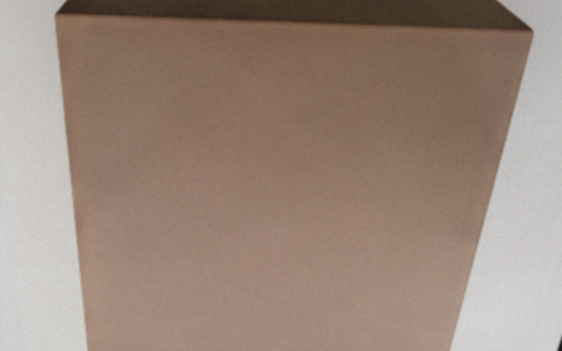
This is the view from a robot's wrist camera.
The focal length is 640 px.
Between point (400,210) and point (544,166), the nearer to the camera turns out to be point (400,210).
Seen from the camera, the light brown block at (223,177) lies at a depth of 0.087 meters.
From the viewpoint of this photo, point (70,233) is 0.165 meters away.
